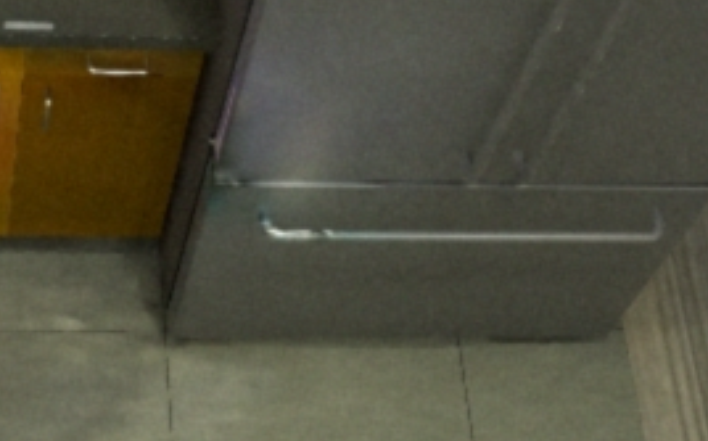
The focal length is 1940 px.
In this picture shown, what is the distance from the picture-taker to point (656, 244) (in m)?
3.625

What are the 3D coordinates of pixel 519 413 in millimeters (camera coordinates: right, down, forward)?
(330, 386, 3920)

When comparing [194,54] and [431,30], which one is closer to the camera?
[431,30]

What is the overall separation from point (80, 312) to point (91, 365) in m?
0.116

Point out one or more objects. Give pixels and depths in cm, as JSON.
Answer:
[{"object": "cabinet door", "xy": [128, 154], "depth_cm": 352.5}]

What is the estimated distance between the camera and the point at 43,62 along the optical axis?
322.5cm

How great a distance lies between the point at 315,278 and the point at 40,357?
0.585 meters

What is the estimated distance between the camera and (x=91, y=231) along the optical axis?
12.369 feet

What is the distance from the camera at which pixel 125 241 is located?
12.877 ft

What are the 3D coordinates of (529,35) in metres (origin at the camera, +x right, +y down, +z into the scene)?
(0.264, -0.279, 2.933)

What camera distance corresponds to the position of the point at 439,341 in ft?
12.996

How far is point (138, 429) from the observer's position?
147.08 inches

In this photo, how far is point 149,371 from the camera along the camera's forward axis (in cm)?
379.9

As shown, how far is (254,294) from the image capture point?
3643mm

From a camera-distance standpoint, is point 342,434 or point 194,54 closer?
point 194,54

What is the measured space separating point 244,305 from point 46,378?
0.422m

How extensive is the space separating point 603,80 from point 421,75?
0.297 meters
